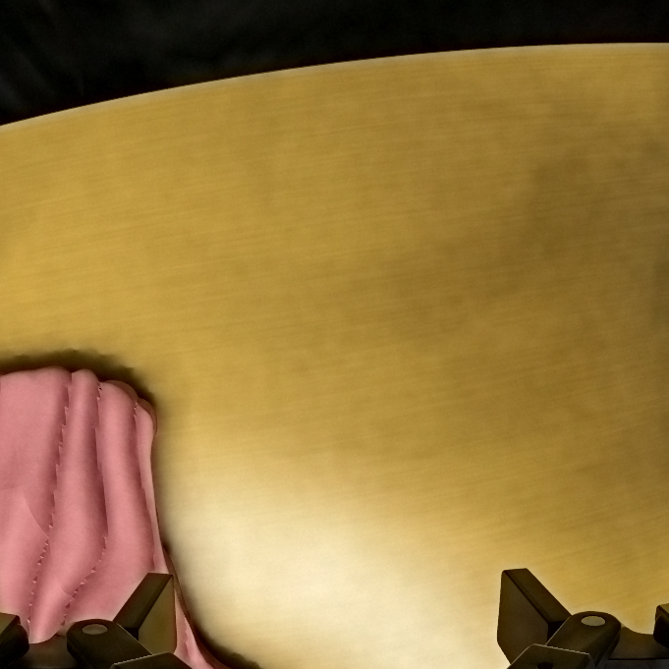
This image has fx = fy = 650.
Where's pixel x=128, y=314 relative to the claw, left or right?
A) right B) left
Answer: B
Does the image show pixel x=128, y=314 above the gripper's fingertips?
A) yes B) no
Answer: A
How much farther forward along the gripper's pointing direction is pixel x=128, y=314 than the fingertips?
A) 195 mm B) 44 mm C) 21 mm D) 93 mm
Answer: A
